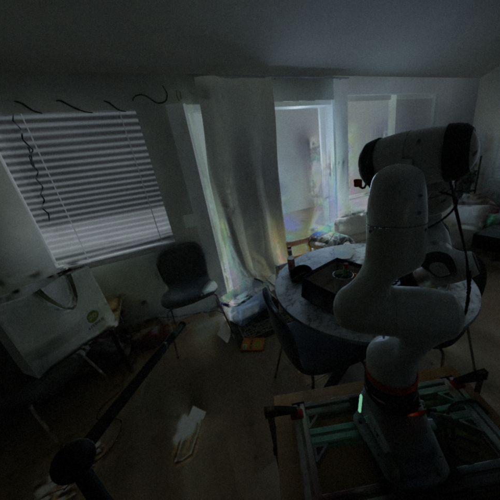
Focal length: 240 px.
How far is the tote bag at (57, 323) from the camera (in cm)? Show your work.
Real span: about 48.1 cm
Edges: (30, 283), (76, 352)
Span in the image = sqrt((76 - 30)^2 + (352 - 283)^2) = 83 px
Depth = focal length * real span / span in the image = 240 * 48.1 / 83 = 139.1 cm
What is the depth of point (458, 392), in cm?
68.3
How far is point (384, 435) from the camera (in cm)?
53.4
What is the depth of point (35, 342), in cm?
125.3
